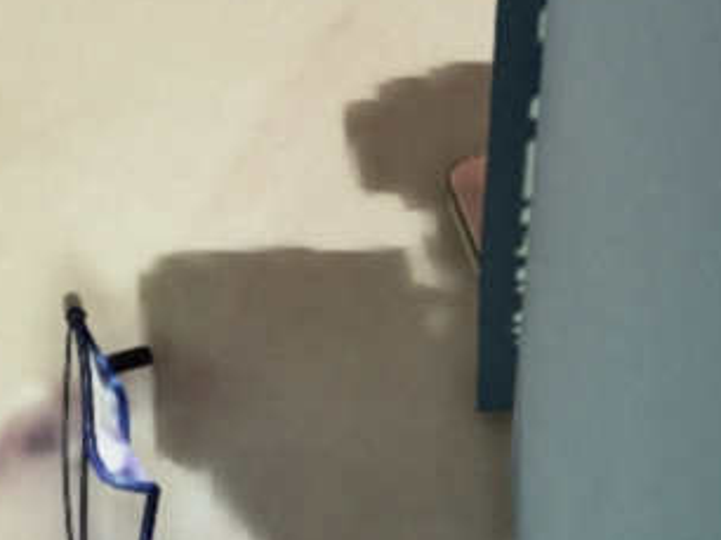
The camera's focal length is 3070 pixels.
**Can you tell how far the spot at pixel (675, 409) is from the camera?**
486 mm

**Looking at this photo, is the spot at pixel (719, 385) or the spot at pixel (521, 336) farther from where the picture was taken?**
the spot at pixel (521, 336)

**Does the gap between the lens and the spot at pixel (531, 234) exceed 1300 mm? Yes or no?**
no

**Find which of the spot at pixel (573, 470) and the spot at pixel (646, 57) lies farther from the camera.**
the spot at pixel (573, 470)

**depth from camera for the spot at pixel (571, 427)**
619 mm

**Give an estimate of the distance between the spot at pixel (521, 336) and the spot at pixel (531, 234).**
32 mm

**How far are the spot at pixel (719, 385) and the spot at pixel (573, 470) from each other?**
174 mm

